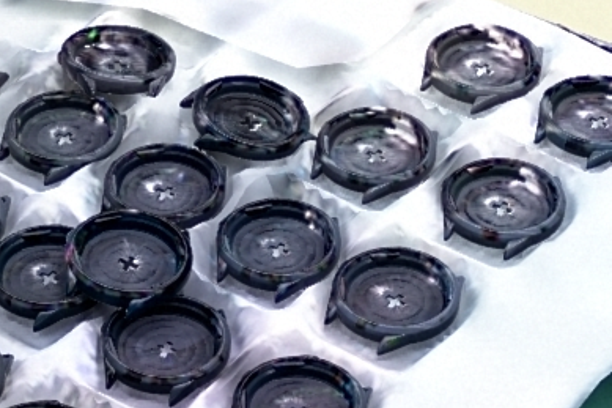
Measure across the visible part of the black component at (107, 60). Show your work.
Actual size ~ 4.7 cm
Opposite edges: (58, 62), (175, 59)
Size in the image = sqrt((175 - 58)**2 + (62 - 59)**2) = 117 px
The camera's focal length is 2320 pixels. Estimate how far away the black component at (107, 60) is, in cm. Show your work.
Depth = focal length * actual size / size in the image = 2320 * 4.7 / 117 = 93.2 cm
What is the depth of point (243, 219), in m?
0.87
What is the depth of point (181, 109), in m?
0.91
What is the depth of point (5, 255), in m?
0.86
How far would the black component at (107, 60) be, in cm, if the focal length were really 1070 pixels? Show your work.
Depth = focal length * actual size / size in the image = 1070 * 4.7 / 117 = 43.0 cm
